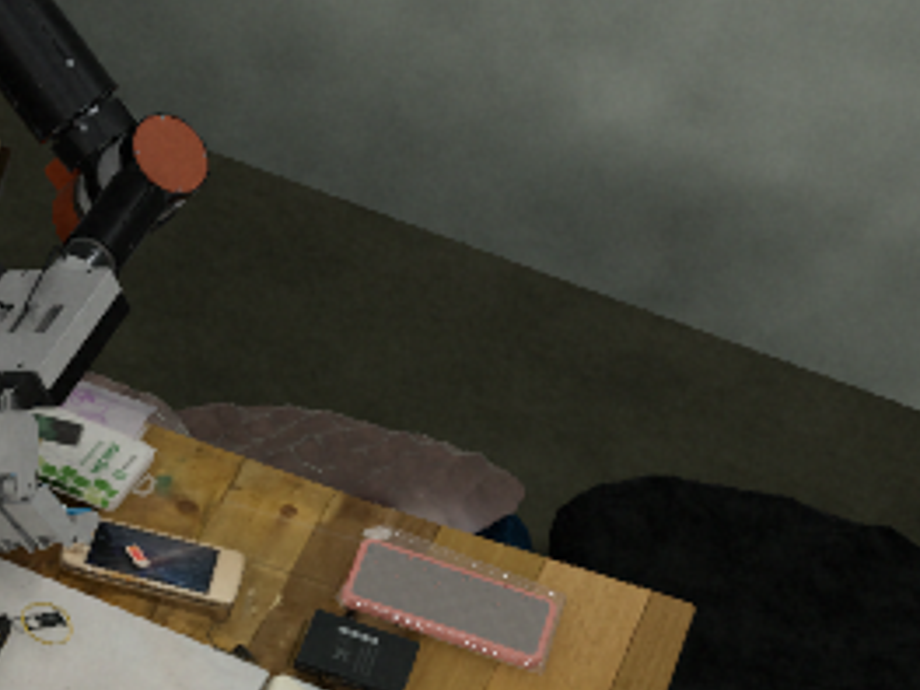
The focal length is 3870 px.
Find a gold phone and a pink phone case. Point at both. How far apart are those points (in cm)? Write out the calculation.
Gold phone: pixel (187, 562), depth: about 288.9 cm
Pink phone case: pixel (432, 604), depth: about 293.2 cm
Gap across the image: about 18.6 cm
Depth gap = 293.2 - 288.9 = 4.3 cm
Total distance = sqrt(gap across the image^2 + depth gap^2) = sqrt(18.6^2 + 4.3^2) = 19.1 cm
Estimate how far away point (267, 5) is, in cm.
472.4
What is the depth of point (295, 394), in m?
4.47
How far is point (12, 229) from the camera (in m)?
4.60
